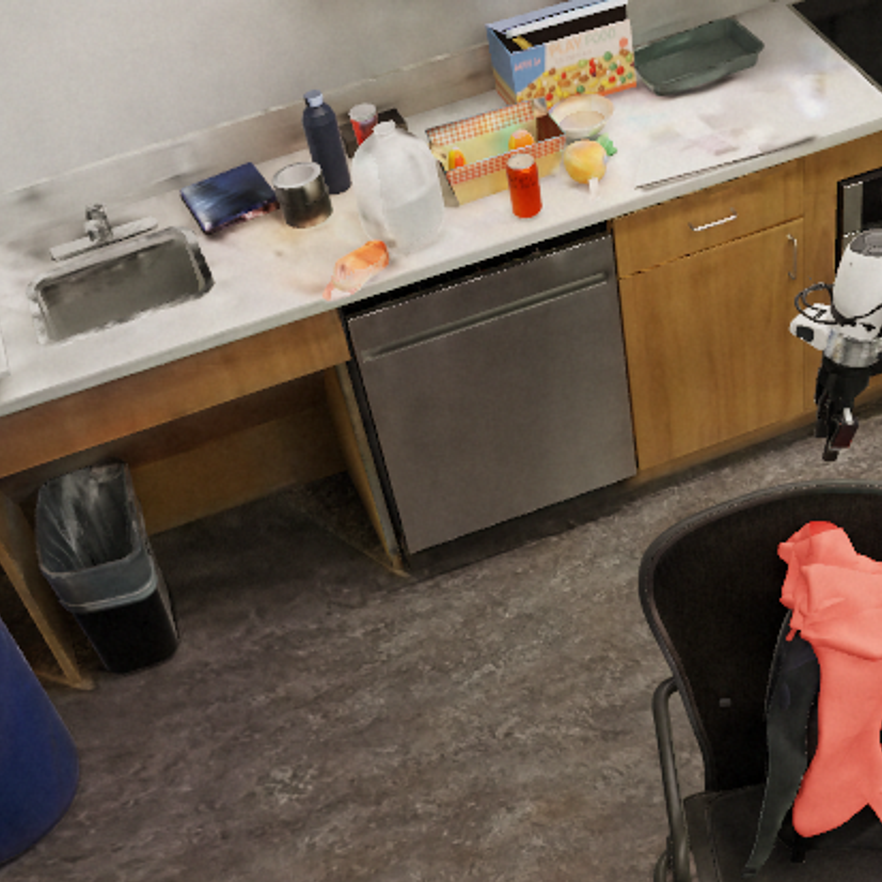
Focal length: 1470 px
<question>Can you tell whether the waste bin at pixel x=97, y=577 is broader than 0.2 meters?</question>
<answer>Yes.</answer>
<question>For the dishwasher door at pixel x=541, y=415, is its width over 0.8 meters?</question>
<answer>No.</answer>
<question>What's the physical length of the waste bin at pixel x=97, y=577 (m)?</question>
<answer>0.50 meters.</answer>
